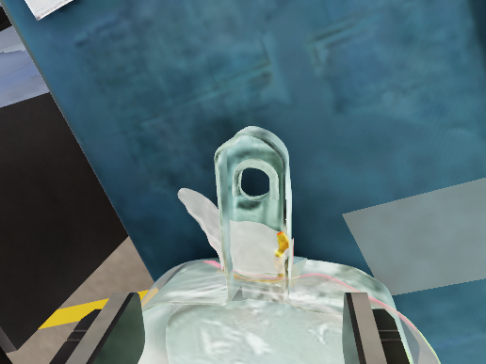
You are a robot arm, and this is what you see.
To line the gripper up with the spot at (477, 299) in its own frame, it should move 0.108 metres to the right and 0.042 metres down.
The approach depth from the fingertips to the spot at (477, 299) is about 0.076 metres.
